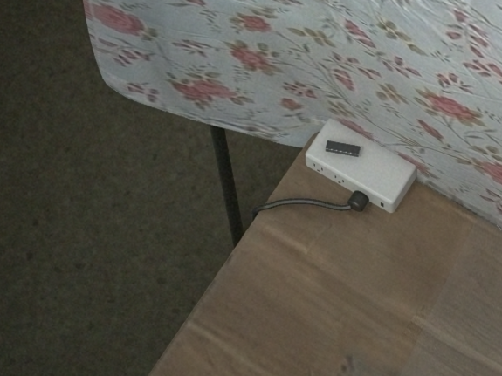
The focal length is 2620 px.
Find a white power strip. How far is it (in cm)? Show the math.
Pixel: (361, 172)
Endpoints: (314, 139), (406, 191)
Apparent size = sqrt((406 - 314)**2 + (191 - 139)**2) = 106 px
Physical size ~ 14.2 cm
Depth = focal length * physical size / apparent size = 2620 * 14.2 / 106 = 351.0 cm
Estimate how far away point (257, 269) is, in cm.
349.2
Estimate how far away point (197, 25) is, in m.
3.320
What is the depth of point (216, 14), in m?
3.265
